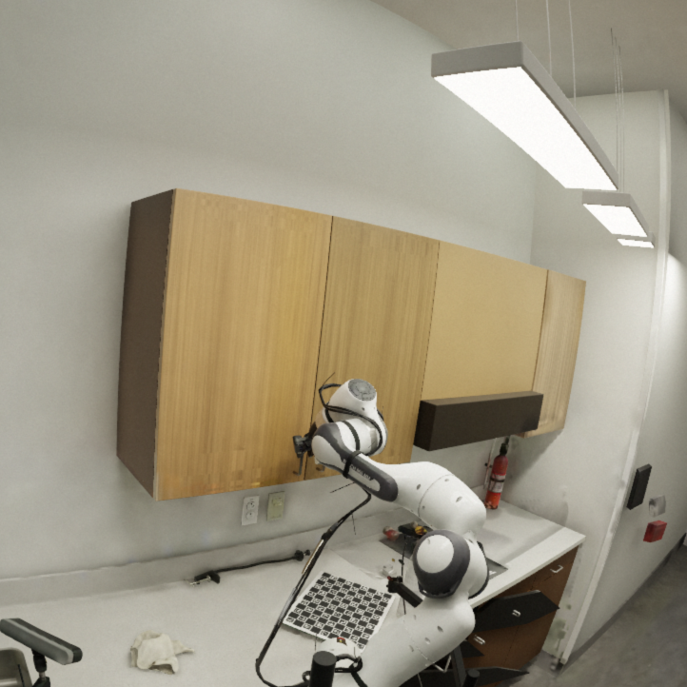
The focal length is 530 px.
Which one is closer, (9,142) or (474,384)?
(9,142)

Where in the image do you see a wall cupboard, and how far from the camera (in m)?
(140,452), 1.290 m

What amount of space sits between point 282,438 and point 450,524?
0.621 metres

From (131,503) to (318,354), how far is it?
2.500ft

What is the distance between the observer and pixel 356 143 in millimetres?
1882

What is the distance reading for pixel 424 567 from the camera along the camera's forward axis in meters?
0.846

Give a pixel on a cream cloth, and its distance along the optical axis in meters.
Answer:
(162, 659), 1.199 meters

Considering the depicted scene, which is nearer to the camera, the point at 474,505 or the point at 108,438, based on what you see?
the point at 474,505

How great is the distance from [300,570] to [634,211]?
178.7 cm

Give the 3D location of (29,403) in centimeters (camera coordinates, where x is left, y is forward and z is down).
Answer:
(86.4, 127.6, 16.4)

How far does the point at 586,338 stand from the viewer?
2508 mm

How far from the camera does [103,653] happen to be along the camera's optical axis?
1.192 meters

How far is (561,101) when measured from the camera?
2.980 ft

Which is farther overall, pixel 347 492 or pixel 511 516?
pixel 511 516

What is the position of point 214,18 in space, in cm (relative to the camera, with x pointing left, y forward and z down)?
(37.6, 144.5, -105.2)

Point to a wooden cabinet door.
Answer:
(257,269)

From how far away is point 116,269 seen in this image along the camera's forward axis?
4.566 feet

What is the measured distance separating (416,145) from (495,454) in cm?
169.7

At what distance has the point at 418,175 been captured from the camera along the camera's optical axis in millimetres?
2114

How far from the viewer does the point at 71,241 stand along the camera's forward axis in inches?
50.94
